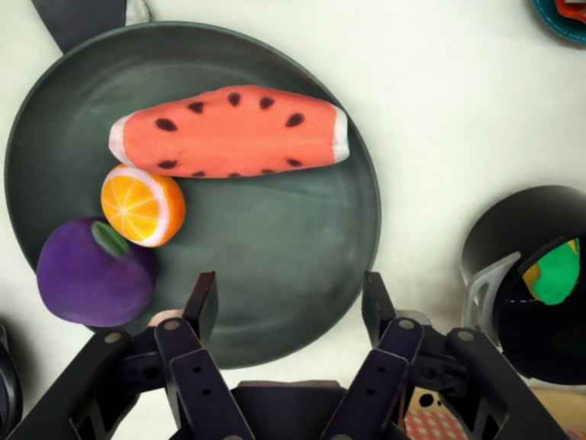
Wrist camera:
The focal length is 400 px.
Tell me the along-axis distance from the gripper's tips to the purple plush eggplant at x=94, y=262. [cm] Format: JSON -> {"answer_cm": 6.0}
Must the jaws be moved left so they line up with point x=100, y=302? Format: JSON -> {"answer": true}
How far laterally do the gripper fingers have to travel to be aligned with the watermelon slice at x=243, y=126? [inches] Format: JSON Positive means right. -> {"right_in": -1.0}
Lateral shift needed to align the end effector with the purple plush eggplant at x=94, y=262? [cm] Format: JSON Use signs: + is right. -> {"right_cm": -12.5}
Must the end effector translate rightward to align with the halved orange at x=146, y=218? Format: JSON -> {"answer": false}
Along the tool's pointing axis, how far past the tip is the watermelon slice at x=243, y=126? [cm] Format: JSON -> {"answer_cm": 6.1}
